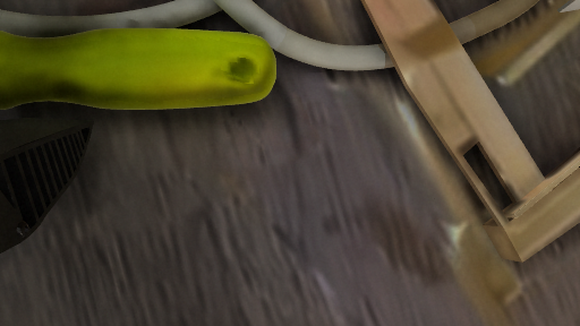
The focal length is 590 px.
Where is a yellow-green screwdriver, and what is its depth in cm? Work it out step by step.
Pixel: (75, 58)
Endpoints: (138, 28), (138, 109)
Apparent size = 109 - 28 = 81 px
True size ~ 2.5 cm
Distance = focal length * true size / apparent size = 590 * 2.5 / 81 = 18.2 cm
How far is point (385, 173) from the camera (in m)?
0.212
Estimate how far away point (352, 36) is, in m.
0.213
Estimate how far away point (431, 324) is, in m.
0.211
